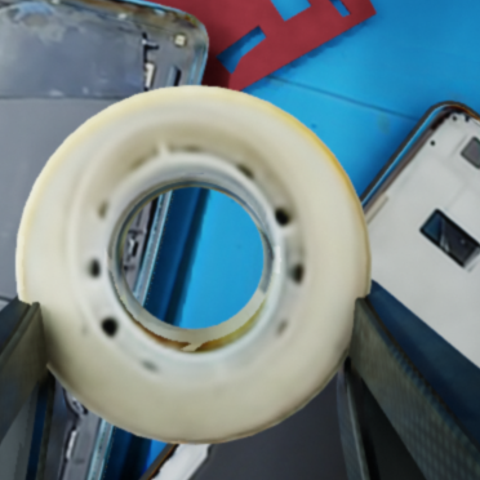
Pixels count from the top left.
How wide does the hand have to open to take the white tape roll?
5.0 centimeters
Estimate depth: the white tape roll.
9.1 centimeters
